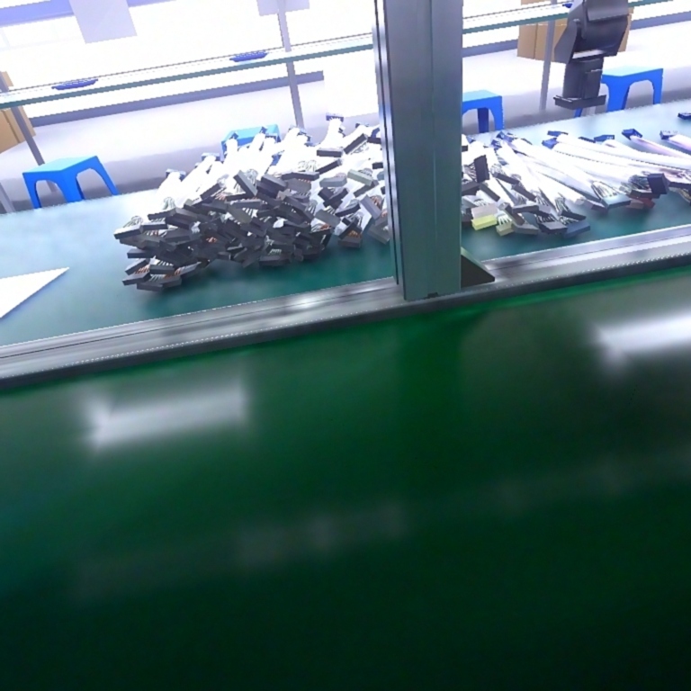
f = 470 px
Does the sleeved wire assembly at (x=649, y=158) appear closer to the camera than the point at (x=415, y=253) in this picture? True or false? Answer: false
Tell me the distance between the metal upright post at (x=424, y=210) and the sleeved wire assembly at (x=649, y=158). Answer: 12.8 inches
When you look at this picture and think about how far things are from the camera, which would you say is nearer, the metal upright post at (x=424, y=210) or the point at (x=311, y=202)? Answer: the metal upright post at (x=424, y=210)
Between the aluminium edge rail at (x=383, y=295) and the point at (x=435, y=321), what's the distance? Answer: 1.9 inches
Estimate the distance that separates the point at (x=601, y=390) and the point at (x=371, y=363). Answer: 5.7 inches
Compute the depth of the aluminium edge rail at (x=383, y=295) in camera coordinates. Answer: 15.0 inches
What's the camera depth reading for the point at (x=371, y=363)? Answer: 12.9 inches
For this image, determine the depth of the point at (x=572, y=255). Answer: 15.5 inches
